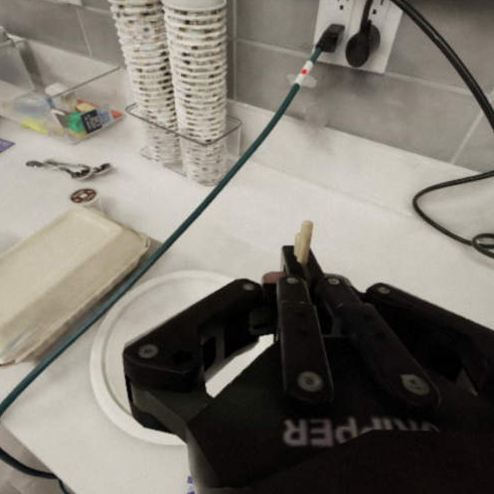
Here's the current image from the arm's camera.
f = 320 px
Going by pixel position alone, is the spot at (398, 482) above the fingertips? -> no
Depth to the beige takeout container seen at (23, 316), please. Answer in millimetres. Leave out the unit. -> 350
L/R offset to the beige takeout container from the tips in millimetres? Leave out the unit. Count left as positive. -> 269
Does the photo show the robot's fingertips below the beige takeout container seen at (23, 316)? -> no
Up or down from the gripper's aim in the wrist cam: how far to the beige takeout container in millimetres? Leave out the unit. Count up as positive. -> -132
